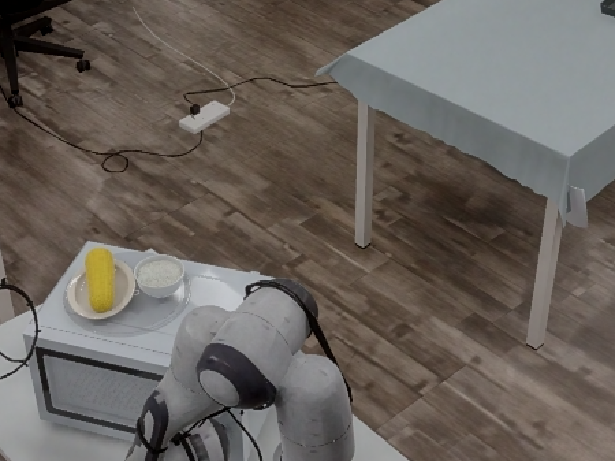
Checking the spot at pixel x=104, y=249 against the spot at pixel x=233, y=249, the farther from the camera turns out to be the spot at pixel x=233, y=249.
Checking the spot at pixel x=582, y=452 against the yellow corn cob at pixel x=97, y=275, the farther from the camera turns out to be the spot at pixel x=582, y=452.
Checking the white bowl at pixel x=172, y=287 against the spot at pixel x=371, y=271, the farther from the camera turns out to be the spot at pixel x=371, y=271.
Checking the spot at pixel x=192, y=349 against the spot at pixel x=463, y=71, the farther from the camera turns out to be the spot at pixel x=463, y=71.
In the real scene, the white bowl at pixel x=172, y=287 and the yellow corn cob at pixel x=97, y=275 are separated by fifteen centimetres, point to point.
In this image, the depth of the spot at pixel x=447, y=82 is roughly three hundred fifty-four centimetres.
